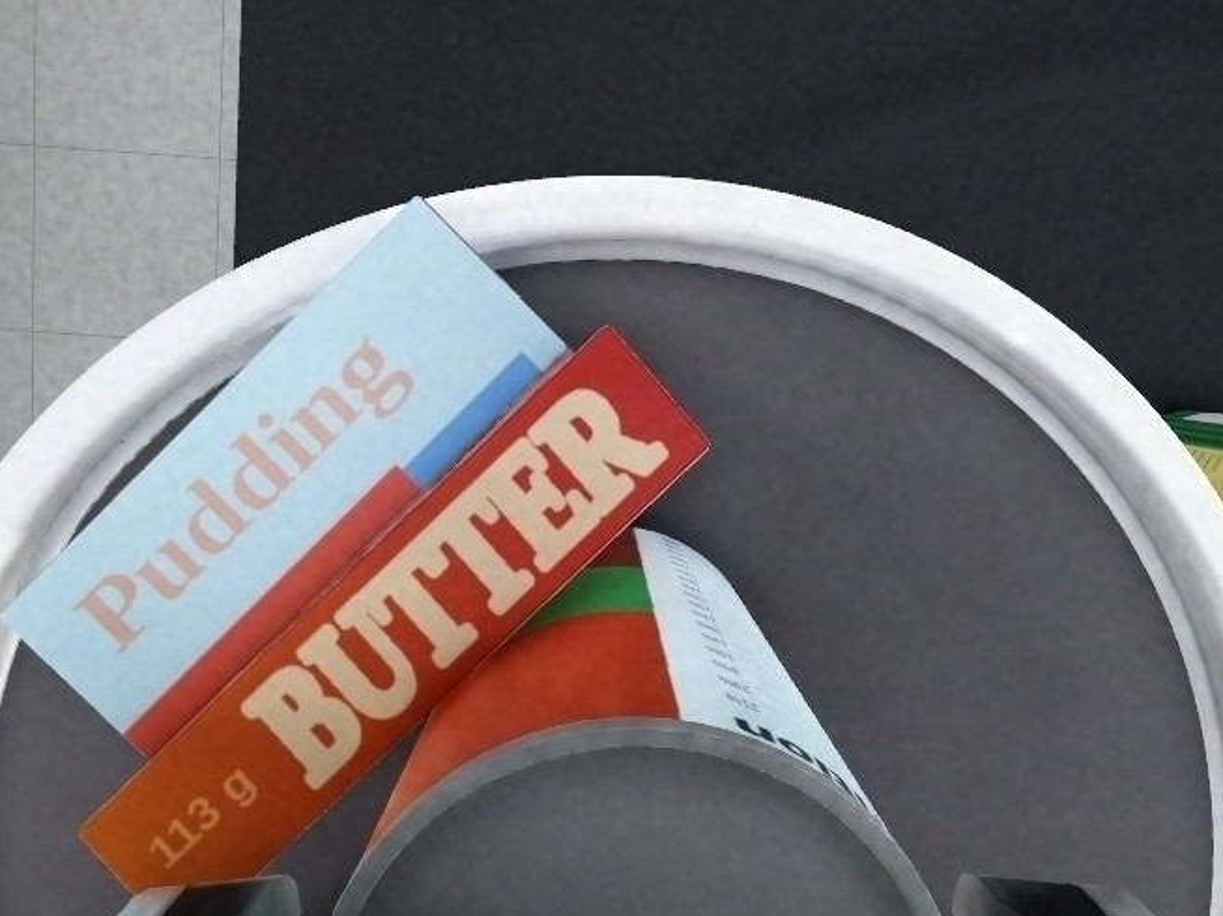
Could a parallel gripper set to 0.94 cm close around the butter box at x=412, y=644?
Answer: No.
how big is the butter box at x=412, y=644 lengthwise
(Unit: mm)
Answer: About 100 mm.
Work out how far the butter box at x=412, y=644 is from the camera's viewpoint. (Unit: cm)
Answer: About 8.7 cm.
